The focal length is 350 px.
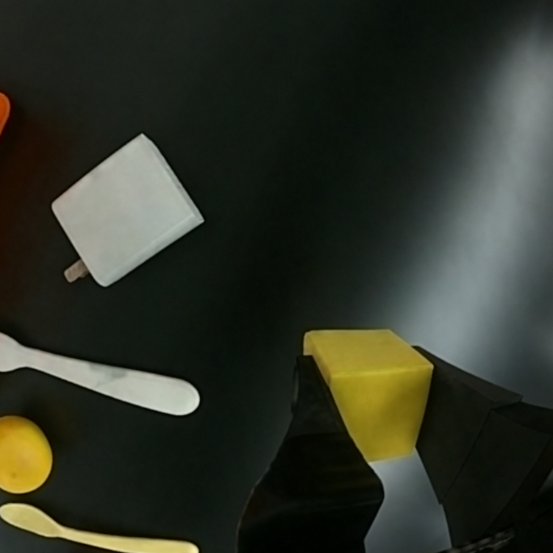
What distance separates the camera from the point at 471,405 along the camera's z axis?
0.262 feet

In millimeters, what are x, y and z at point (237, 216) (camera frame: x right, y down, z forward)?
(-18, -28, 161)

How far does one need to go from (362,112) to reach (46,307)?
0.637 feet

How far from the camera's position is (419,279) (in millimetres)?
176

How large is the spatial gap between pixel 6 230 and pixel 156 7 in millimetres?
146

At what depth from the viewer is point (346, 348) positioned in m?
0.110

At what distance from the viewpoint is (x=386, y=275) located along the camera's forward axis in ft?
0.569

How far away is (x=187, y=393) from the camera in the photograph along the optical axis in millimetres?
167

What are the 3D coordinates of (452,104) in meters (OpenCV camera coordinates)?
(0.102, -0.094, 0.163)

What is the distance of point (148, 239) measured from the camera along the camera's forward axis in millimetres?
130

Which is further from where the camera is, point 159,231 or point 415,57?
point 415,57

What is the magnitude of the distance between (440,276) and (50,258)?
20.8 centimetres

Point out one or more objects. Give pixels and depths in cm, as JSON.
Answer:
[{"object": "yellow spoon", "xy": [27, 512], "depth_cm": 17.4}, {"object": "white fork", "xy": [169, 397], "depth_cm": 16.5}, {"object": "white charger plug", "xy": [142, 186], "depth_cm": 12.6}]

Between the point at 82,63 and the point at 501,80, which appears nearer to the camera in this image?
the point at 82,63

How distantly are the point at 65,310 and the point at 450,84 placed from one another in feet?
0.808

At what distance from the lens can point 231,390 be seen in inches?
6.87

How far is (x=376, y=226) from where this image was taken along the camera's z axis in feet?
0.554
